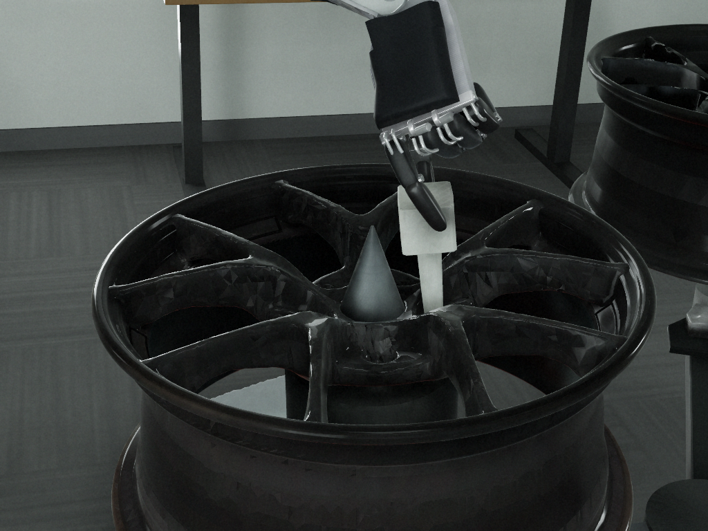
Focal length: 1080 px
Seen from the camera, the surface at (211, 194) lies at a depth of 3.4 feet.
The distance between the lens and the surface at (648, 133) is 4.3 feet.
In this image, the depth of the surface at (688, 509) is roughly 3.8 feet.
In this photo, of the surface at (700, 464) and the surface at (630, 457), the one closer to the camera is the surface at (700, 464).
Relative to the surface at (413, 484), the surface at (278, 371) is further back by 6.1 feet.
distance from the surface at (648, 133) to the surface at (688, 509) is roughly 1.5 feet
The direct distance between the surface at (700, 464) and the surface at (630, 457) works out to 3.8 feet.
Straight-line distance, the surface at (278, 371) to the surface at (413, 484): 6.2 feet.
